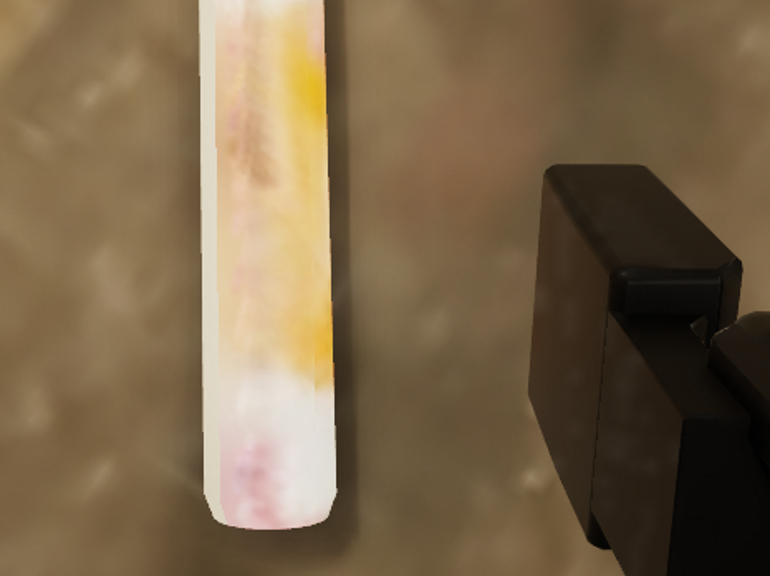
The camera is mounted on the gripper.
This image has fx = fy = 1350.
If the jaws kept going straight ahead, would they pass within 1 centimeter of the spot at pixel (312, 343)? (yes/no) No
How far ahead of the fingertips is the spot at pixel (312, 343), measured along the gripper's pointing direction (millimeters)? 38 millimeters
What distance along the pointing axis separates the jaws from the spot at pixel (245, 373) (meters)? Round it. 0.04 meters
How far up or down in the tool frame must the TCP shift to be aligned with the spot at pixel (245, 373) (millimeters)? 24 millimeters down
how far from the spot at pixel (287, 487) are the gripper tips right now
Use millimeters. 48 millimeters
